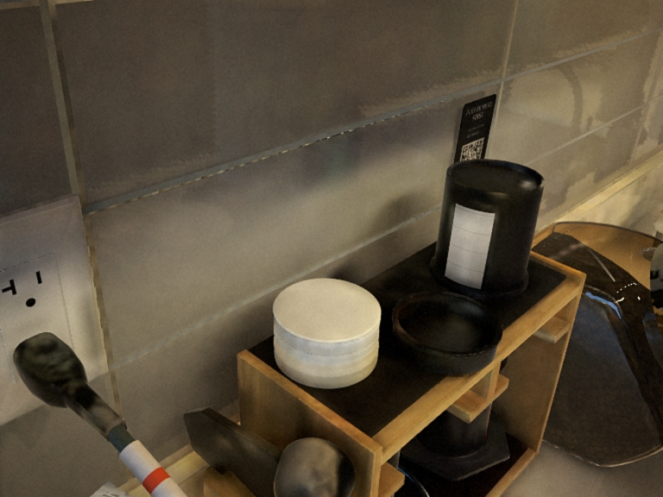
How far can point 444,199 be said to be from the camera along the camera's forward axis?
1.545ft

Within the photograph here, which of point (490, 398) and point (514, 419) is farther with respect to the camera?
point (514, 419)

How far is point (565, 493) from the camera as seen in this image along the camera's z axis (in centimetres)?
56.6

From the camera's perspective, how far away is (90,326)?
1.165 ft

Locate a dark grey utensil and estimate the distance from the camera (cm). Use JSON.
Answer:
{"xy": [239, 449], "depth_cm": 37.5}

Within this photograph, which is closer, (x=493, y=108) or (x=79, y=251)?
(x=79, y=251)

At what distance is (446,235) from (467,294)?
1.78 inches

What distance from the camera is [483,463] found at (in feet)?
1.78

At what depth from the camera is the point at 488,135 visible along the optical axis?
1.955 ft

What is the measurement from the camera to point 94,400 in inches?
11.61

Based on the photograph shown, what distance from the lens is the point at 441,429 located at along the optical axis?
535mm

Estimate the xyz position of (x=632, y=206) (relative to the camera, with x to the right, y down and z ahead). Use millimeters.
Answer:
(448, -62, 968)

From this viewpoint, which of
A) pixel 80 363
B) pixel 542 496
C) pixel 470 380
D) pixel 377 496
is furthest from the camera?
pixel 542 496

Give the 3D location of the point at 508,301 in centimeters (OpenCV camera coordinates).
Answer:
(12.9, 3.9, 47.2)

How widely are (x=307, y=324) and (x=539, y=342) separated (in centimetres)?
25.5

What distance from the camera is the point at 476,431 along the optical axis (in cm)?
54.0

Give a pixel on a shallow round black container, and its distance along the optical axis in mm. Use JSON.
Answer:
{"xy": [461, 340], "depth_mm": 426}

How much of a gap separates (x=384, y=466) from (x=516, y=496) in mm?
233

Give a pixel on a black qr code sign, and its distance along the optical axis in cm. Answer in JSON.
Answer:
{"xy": [476, 113], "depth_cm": 56.3}

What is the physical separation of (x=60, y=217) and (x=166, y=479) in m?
0.14
